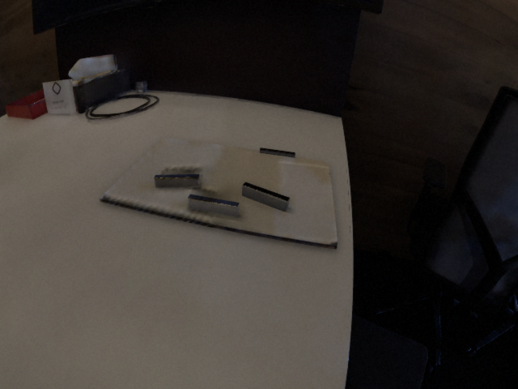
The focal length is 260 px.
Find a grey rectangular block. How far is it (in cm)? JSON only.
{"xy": [276, 198], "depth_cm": 29.7}
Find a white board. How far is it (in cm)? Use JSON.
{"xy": [135, 188], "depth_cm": 31.2}
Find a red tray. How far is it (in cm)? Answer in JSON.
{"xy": [24, 109], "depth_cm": 53.3}
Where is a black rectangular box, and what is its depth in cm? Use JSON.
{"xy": [87, 99], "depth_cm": 57.3}
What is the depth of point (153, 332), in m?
0.17
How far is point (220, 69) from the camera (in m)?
0.68
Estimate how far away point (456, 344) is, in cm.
79.7
